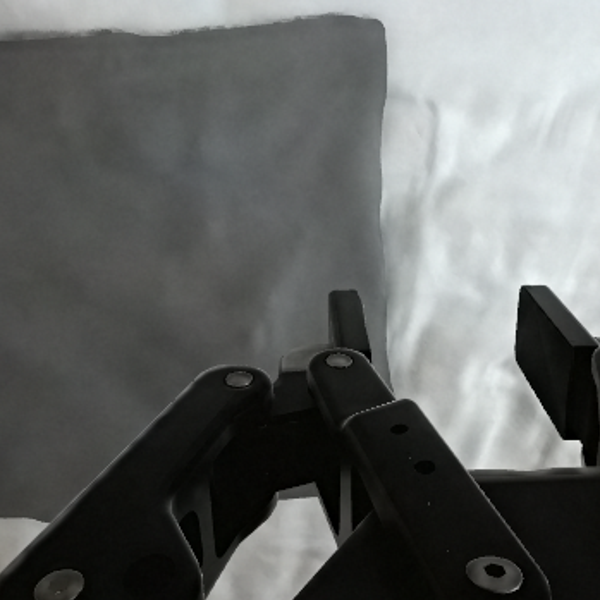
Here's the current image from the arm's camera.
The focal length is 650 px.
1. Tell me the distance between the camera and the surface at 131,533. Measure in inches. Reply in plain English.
The camera's distance to the surface at 131,533 comes out to 3.3 inches.
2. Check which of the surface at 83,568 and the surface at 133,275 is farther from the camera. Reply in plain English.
Of the pair the surface at 83,568 and the surface at 133,275, the one farther out is the surface at 133,275.
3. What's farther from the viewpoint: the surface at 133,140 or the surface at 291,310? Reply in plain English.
From the camera's viewpoint, the farther of the surface at 133,140 and the surface at 291,310 is the surface at 291,310.
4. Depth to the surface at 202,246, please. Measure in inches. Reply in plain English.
The estimated depth of the surface at 202,246 from the camera is 13.5 inches.
